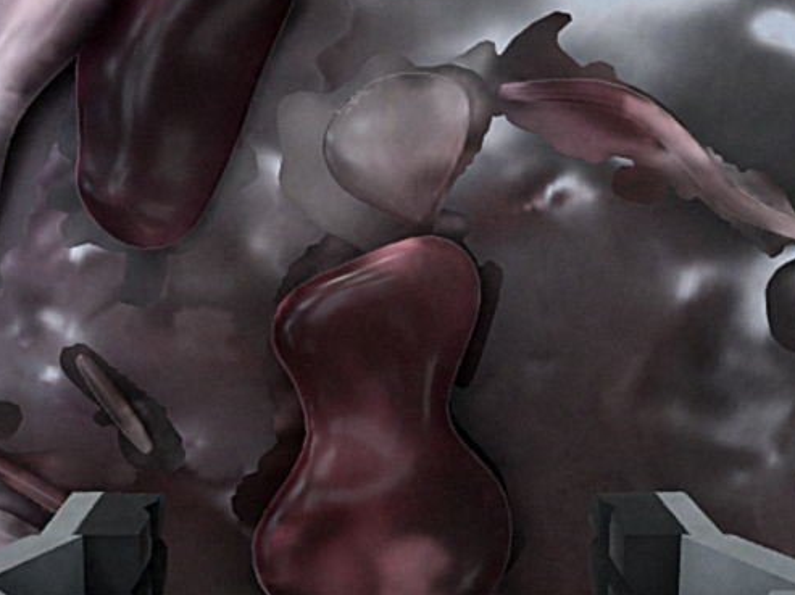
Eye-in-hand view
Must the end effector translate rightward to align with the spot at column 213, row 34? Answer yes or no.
No.

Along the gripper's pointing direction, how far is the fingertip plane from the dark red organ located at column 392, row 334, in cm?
The dark red organ located at column 392, row 334: 2.5 cm.

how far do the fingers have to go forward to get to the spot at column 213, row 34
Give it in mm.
Roughly 26 mm ahead of the tips.

